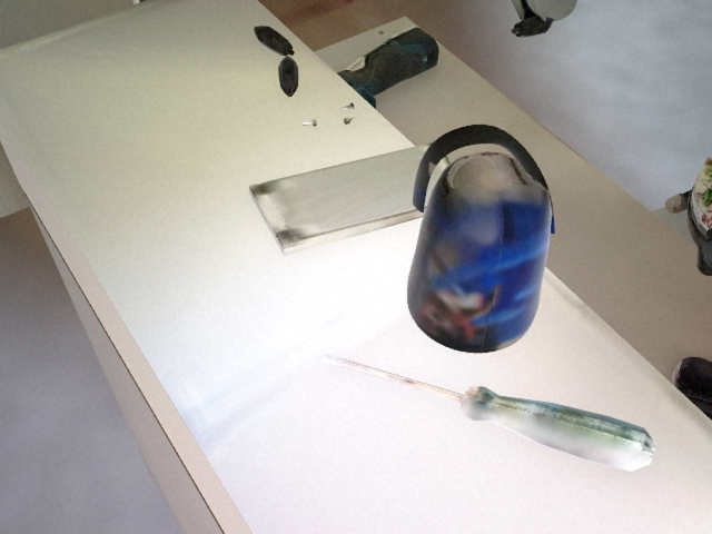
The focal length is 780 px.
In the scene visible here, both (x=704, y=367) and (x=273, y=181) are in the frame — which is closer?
(x=273, y=181)

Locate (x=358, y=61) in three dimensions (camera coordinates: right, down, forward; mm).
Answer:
(3, -252, 960)

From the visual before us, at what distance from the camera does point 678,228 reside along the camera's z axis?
4.719ft

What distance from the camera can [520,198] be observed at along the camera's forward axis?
489 millimetres

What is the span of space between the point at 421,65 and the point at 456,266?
0.544m

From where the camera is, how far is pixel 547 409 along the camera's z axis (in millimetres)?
505

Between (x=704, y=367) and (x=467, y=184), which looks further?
(x=704, y=367)

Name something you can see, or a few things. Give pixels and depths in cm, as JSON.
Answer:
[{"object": "teal cordless drill", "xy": [395, 56], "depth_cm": 96.7}, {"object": "green handled screwdriver", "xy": [532, 416], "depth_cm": 50.5}, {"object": "blue rounded cylinder", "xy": [492, 308], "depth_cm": 52.8}]

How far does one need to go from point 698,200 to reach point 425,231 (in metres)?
0.286

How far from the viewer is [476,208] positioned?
0.483 metres

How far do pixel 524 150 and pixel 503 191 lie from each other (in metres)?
0.030

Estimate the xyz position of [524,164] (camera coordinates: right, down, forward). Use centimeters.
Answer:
(10.5, -6.4, 48.9)

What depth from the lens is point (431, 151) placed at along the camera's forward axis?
1.632 feet

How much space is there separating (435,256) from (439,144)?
7.6cm

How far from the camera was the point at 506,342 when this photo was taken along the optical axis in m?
0.560

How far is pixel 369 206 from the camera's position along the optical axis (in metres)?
0.642

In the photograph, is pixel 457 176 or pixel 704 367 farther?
pixel 704 367

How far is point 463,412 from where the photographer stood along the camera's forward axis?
1.706 feet
